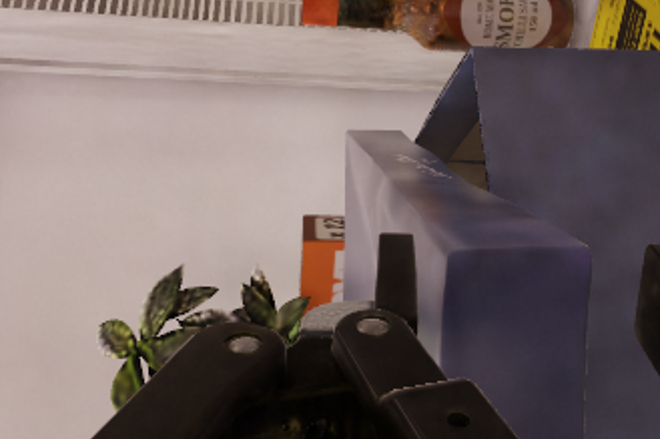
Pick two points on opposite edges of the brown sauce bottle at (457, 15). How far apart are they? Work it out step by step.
True size ≈ 15.3 cm
Edge pixels: (339, 7), (573, 23)
Size in the image = √((573 − 339)² + (23 − 7)²) = 235 px
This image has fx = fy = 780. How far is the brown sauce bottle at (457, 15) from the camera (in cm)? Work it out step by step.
Depth = focal length × true size ÷ size in the image = 780 × 15.3 ÷ 235 = 50.8 cm
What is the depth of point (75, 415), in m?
1.167
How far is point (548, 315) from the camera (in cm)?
16.3
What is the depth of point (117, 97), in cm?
141.7
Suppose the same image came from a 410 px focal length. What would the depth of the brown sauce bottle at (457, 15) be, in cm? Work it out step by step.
Depth = focal length × true size ÷ size in the image = 410 × 15.3 ÷ 235 = 26.7 cm
